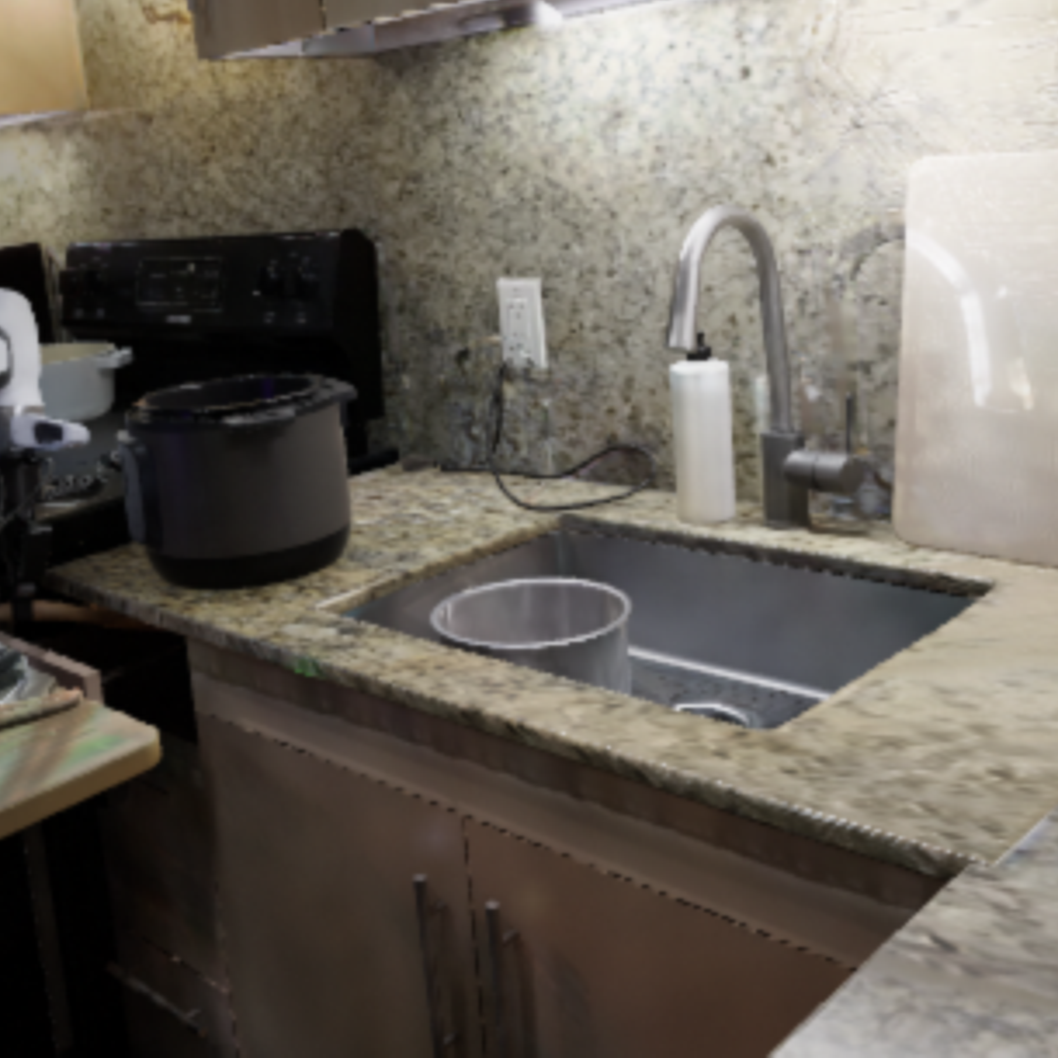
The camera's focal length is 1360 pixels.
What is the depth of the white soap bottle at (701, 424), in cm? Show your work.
Physical size ≈ 18.3 cm
Edge pixels: (698, 361), (707, 526)
Apparent size = √((707 - 698)² + (526 - 361)²) = 165 px
Depth = focal length × physical size / apparent size = 1360 × 18.3 / 165 = 150.8 cm
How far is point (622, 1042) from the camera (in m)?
1.053
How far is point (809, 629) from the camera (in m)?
1.390
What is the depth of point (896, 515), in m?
1.355
